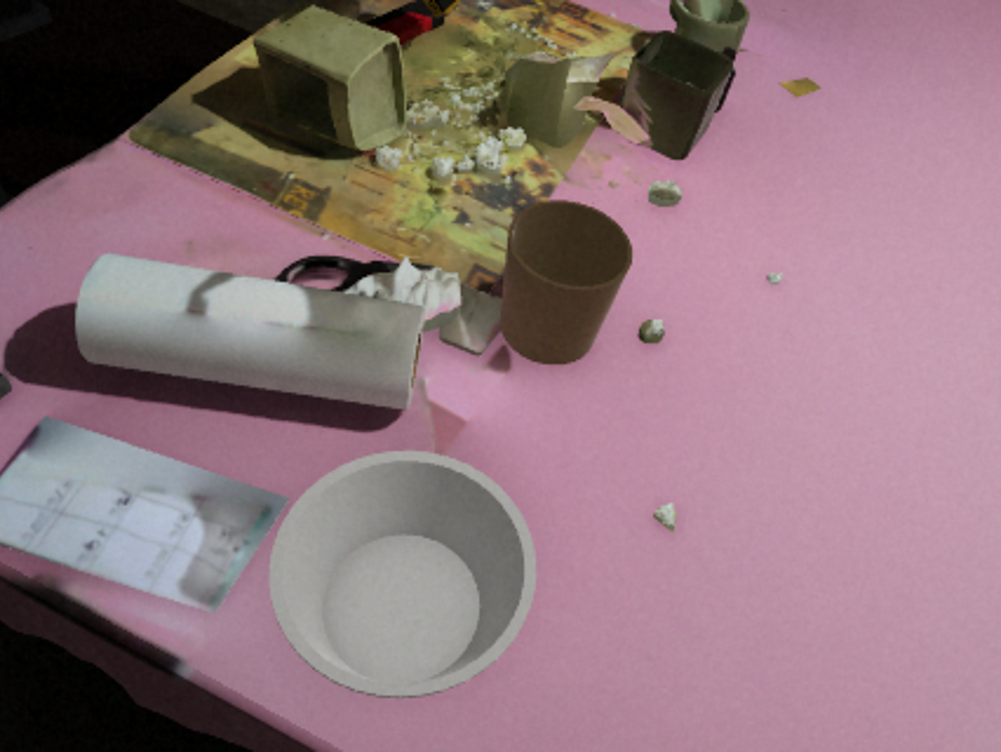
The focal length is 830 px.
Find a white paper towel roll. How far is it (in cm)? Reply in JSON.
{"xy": [139, 330], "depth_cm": 47.7}
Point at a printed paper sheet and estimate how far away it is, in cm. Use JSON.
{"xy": [78, 513], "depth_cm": 45.8}
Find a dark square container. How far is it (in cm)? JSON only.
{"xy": [680, 99], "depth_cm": 72.2}
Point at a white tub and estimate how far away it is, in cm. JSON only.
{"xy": [351, 567], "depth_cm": 46.8}
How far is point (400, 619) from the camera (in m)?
0.46
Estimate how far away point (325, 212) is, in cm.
63.6
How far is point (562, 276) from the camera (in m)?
0.62
